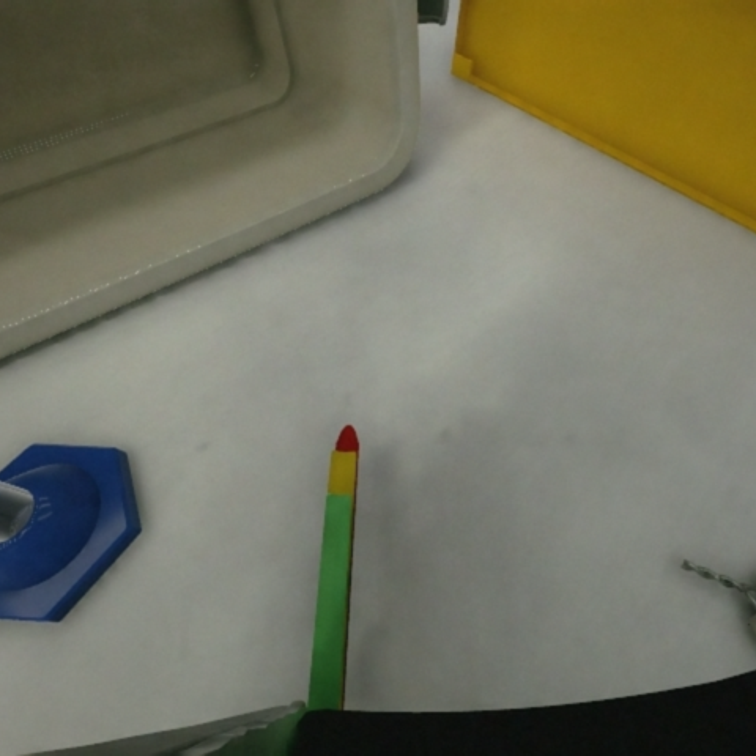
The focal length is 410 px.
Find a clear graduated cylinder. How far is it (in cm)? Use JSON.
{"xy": [5, 570], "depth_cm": 11.3}
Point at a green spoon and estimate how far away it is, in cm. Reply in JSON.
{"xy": [333, 536], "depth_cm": 9.6}
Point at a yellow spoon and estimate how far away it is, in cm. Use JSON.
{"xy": [345, 476], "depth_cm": 10.7}
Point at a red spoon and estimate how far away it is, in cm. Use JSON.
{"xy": [348, 438], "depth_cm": 11.6}
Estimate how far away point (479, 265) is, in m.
0.188
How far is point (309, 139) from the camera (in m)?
0.223
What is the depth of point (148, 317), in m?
0.174
